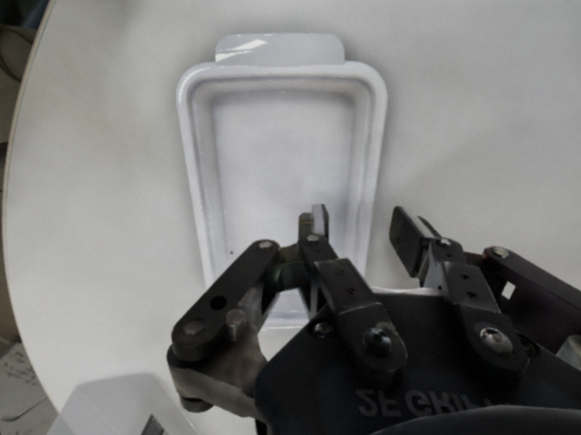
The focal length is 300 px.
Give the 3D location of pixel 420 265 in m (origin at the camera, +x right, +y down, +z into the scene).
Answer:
(0.058, 0.021, 0.134)

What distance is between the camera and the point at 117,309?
233mm

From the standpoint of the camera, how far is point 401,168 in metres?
0.176

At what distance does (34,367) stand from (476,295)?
0.354m

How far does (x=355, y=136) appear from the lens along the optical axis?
0.529 ft

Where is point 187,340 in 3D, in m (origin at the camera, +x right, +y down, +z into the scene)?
(-0.026, 0.031, 0.076)

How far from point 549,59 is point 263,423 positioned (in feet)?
0.658

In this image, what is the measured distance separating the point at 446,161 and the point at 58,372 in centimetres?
35.8

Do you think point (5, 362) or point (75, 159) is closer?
point (75, 159)

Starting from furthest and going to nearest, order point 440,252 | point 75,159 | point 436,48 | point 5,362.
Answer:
point 5,362 → point 75,159 → point 436,48 → point 440,252

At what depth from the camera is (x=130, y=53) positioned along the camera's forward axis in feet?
0.506

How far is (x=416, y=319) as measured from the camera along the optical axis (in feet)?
0.287

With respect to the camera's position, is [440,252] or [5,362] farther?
[5,362]

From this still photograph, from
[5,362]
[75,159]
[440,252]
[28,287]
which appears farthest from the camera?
[5,362]

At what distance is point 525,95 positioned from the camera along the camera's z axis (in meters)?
0.156

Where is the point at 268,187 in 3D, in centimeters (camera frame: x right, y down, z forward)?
(-1.3, -1.8, 18.0)

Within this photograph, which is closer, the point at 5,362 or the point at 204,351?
the point at 204,351

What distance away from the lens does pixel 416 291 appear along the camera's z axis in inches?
3.85

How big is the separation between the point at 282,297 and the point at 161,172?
115 mm

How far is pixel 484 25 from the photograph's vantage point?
0.144 meters

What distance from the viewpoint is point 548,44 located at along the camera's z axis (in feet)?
0.480

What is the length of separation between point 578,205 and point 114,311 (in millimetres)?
325

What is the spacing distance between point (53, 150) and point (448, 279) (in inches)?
8.54
